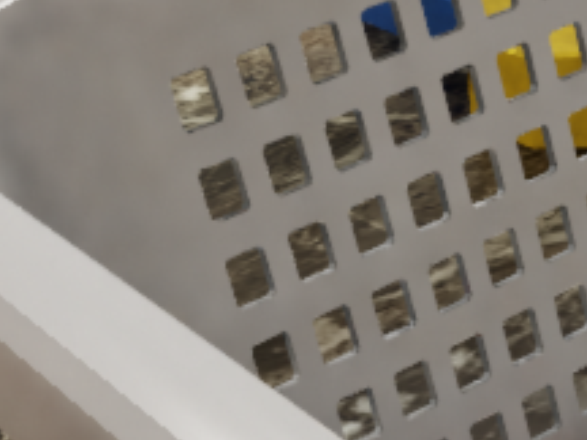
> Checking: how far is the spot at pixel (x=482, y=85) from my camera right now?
28.3 cm.
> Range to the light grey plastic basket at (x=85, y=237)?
Looks like 24.8 cm.
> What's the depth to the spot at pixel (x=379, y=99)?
About 27.4 cm.
